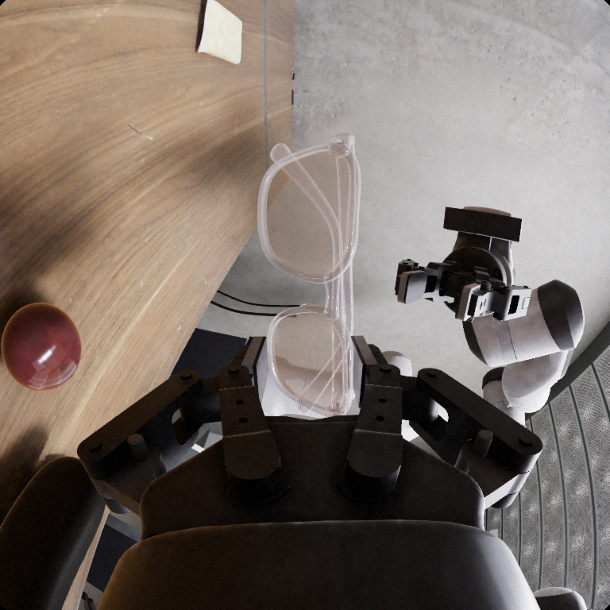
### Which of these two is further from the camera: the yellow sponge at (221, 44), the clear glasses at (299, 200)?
The yellow sponge

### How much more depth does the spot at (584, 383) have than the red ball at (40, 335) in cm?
87.1 centimetres

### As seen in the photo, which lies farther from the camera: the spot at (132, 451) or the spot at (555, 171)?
The spot at (555, 171)

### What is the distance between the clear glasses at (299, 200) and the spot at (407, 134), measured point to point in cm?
73.3 centimetres

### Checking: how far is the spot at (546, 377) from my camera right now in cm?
39.2 centimetres

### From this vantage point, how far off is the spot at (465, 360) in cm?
125.1 centimetres

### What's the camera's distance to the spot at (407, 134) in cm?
66.2 centimetres

